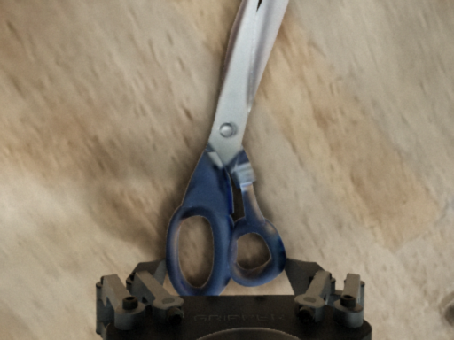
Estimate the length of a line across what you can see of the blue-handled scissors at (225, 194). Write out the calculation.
Physical size ≈ 15.0 cm
Endpoints: (225, 287), (227, 47)
Apparent size = √((227 − 225)² + (287 − 47)²) = 240 px
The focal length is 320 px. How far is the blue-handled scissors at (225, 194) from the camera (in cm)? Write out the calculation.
Depth = focal length × physical size ÷ apparent size = 320 × 15.0 ÷ 240 = 20.0 cm
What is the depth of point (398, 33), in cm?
18.5
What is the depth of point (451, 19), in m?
0.184
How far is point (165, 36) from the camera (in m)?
0.181
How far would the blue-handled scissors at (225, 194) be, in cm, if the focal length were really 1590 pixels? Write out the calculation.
Depth = focal length × physical size ÷ apparent size = 1590 × 15.0 ÷ 240 = 99.4 cm
